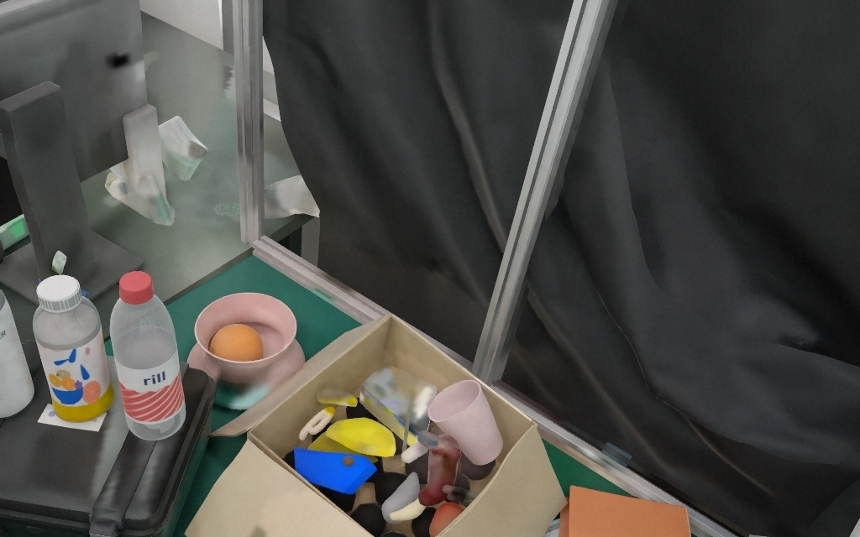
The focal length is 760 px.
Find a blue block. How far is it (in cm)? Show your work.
Position in the image: (342, 466)
Endpoints: (294, 466), (369, 477)
Apparent size = sqrt((369 - 294)**2 + (477 - 466)**2) = 76 px
True size ~ 8.9 cm
Depth = focal length * true size / apparent size = 760 * 8.9 / 76 = 89.0 cm
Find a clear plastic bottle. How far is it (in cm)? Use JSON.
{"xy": [144, 351], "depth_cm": 74.8}
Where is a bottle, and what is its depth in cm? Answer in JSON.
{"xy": [76, 348], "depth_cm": 78.3}
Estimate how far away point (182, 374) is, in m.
0.920
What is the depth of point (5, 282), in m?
1.150
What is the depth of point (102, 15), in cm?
108.6
